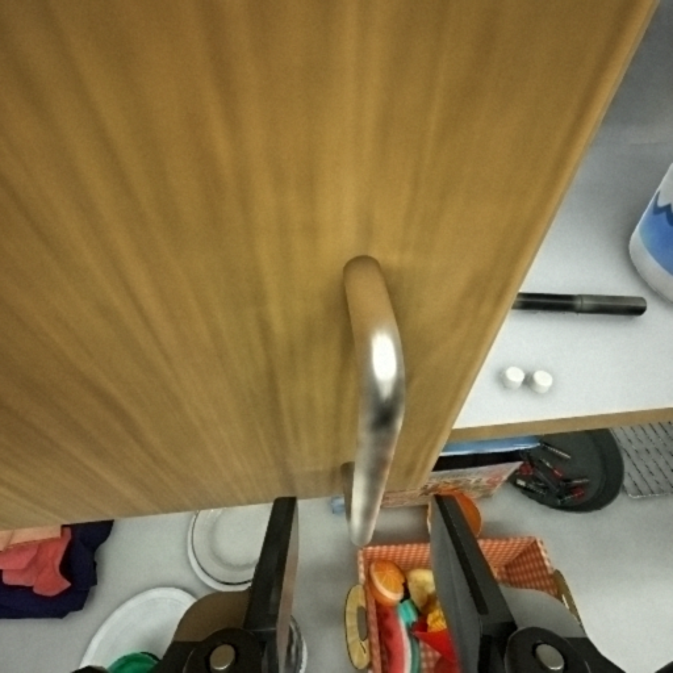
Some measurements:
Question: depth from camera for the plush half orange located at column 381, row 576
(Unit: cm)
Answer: I'd say 50.8 cm.

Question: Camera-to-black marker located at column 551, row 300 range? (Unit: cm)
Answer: Roughly 23.1 cm.

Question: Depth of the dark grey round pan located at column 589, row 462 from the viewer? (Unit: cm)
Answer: About 69.4 cm.

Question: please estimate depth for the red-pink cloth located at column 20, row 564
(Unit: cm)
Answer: Looks like 55.9 cm.

